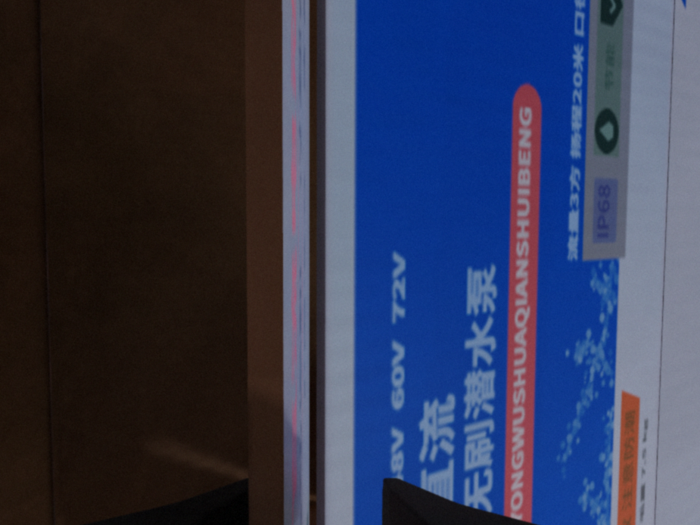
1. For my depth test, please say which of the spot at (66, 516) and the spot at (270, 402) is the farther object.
the spot at (66, 516)
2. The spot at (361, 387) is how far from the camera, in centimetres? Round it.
19 cm
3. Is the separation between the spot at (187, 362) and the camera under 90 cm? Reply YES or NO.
YES
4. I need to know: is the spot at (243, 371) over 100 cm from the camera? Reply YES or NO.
NO
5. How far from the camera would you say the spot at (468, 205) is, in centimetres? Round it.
21 cm
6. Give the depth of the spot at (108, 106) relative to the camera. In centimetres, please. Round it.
37 cm
